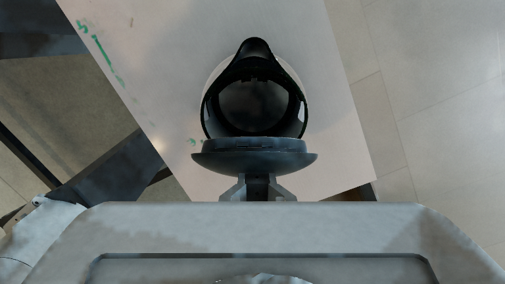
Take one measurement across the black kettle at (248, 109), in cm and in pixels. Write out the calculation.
Actual size ~ 11.4 cm
Opposite edges: (200, 119), (306, 98)
Size in the image = sqrt((306 - 200)**2 + (119 - 98)**2) = 108 px
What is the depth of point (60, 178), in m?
1.38
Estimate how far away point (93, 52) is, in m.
0.41
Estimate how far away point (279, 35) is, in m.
0.40
